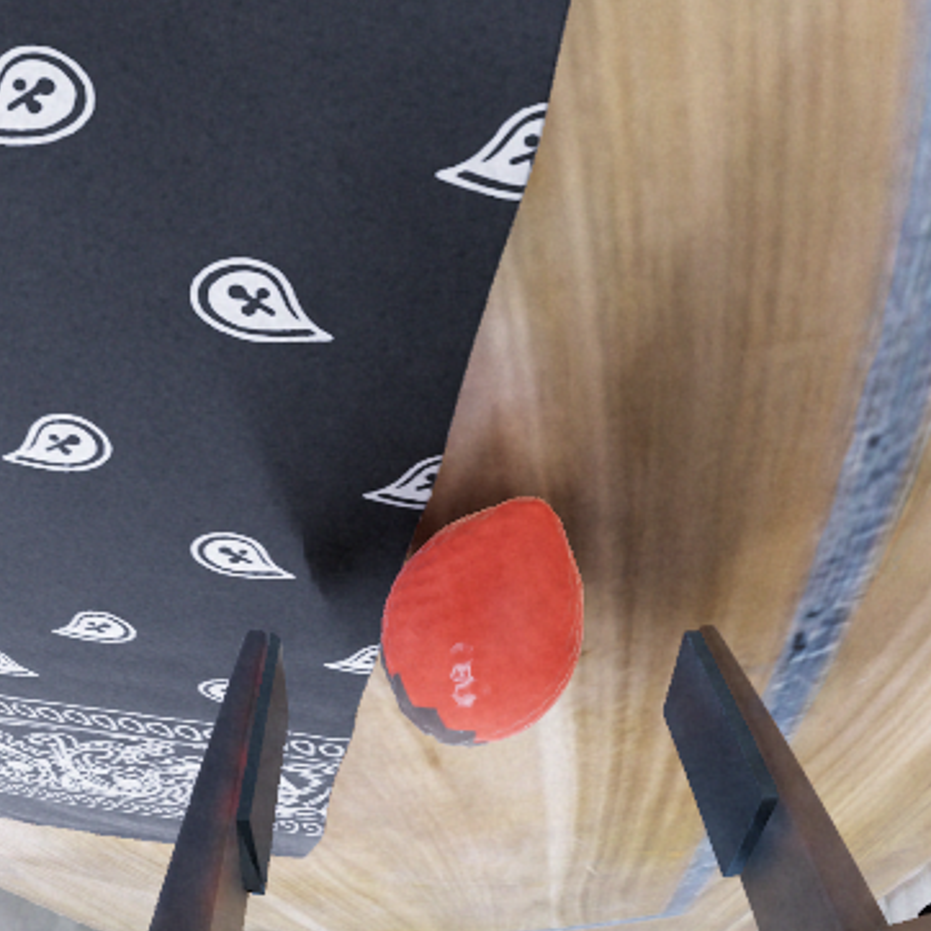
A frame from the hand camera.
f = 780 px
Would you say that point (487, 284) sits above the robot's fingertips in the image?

yes

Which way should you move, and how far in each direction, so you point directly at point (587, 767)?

right: 5.4 cm / down: 11.2 cm

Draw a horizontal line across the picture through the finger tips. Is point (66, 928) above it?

no

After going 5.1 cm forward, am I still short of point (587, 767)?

yes

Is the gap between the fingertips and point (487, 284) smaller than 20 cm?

yes

